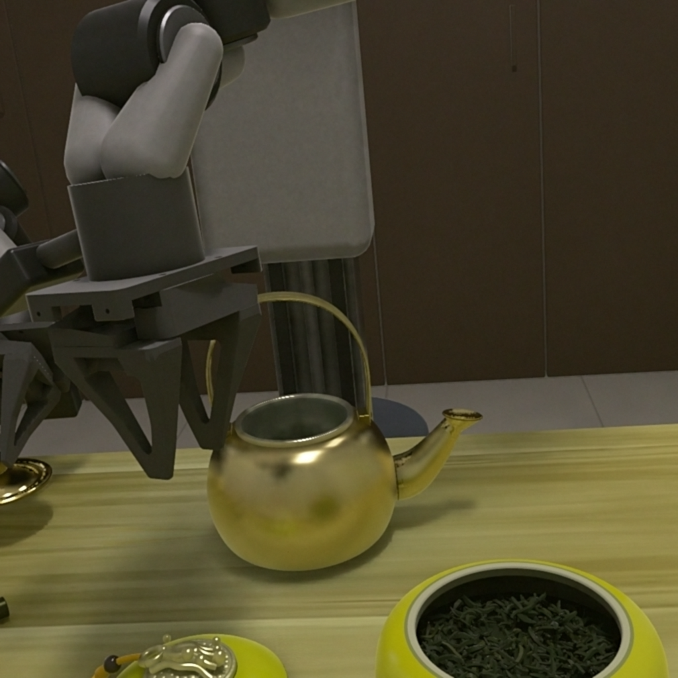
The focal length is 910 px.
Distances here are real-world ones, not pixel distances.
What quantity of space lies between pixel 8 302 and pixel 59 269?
0.101ft

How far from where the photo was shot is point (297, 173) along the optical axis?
0.87m

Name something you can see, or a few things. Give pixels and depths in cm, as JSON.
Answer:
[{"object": "brass teapot", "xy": [277, 508], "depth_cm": 56.3}]

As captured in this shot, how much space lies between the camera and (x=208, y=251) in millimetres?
477

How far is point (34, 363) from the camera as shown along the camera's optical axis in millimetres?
679

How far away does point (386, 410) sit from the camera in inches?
60.60

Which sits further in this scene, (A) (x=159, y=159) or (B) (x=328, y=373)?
(B) (x=328, y=373)

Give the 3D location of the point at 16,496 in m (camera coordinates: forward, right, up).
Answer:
(0.648, -0.229, -0.112)

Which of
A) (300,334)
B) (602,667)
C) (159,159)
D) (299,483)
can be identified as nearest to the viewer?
(602,667)

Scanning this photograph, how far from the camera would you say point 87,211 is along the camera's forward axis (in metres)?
0.41

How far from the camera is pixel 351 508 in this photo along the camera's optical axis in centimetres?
57.1

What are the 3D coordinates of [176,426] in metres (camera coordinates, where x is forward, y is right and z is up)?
(0.434, -0.077, -0.042)

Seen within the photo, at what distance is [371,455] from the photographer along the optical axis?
58.7 cm

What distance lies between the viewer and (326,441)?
0.58 m

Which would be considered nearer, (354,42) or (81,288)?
(81,288)

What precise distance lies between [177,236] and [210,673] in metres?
0.23

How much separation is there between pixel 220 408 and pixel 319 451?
0.387 ft

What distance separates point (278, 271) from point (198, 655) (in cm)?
60.0
